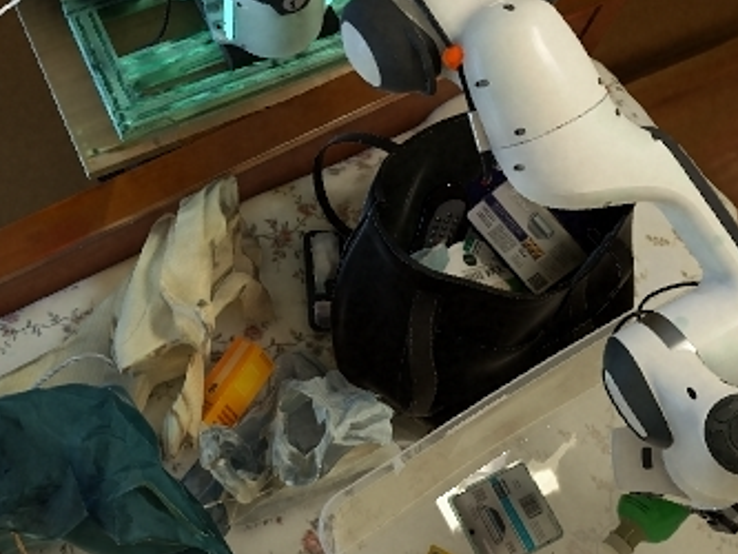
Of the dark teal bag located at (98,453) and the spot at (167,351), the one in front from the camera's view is the dark teal bag located at (98,453).
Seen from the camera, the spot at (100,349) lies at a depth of 1.232 metres.
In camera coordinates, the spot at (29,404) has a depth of 1.008 metres.
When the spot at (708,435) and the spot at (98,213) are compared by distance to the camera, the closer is the spot at (708,435).
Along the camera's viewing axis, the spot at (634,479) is 1.015 metres out.
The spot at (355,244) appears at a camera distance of 1.157 metres.
